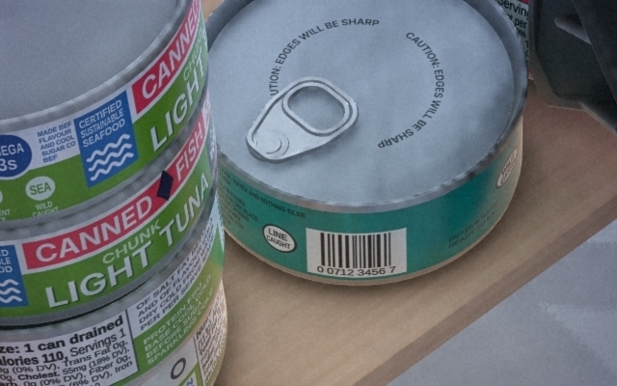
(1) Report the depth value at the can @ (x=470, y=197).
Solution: 48.8 cm
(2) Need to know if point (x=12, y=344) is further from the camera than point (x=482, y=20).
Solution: no
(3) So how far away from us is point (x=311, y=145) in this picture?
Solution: 48.9 cm
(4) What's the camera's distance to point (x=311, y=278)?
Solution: 50.0 cm
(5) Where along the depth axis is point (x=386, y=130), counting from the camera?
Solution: 49.3 cm
